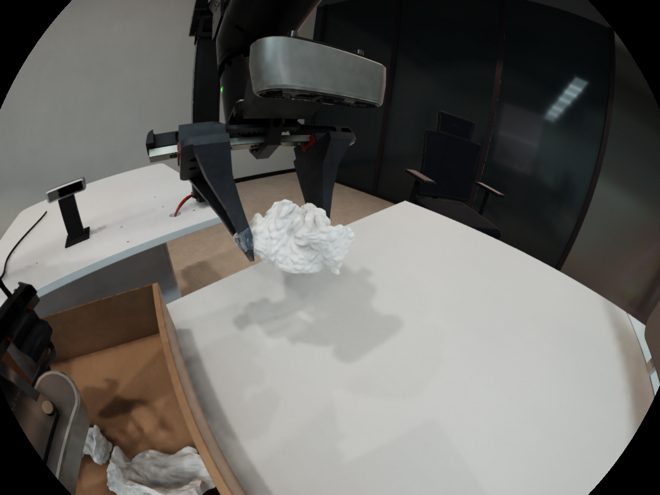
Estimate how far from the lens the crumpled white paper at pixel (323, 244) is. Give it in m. Estimated at 0.154 m.
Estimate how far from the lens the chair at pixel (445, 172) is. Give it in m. Estimated at 1.493 m.
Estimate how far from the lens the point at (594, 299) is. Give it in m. Estimated at 0.308 m.
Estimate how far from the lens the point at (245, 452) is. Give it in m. Estimated at 0.126 m.
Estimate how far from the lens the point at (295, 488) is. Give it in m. Estimated at 0.107 m.
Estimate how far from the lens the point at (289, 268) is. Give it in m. Estimated at 0.162 m.
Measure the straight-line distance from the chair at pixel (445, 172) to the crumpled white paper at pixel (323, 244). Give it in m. Around 1.633 m.
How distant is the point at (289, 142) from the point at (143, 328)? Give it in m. Straight line: 0.219 m.
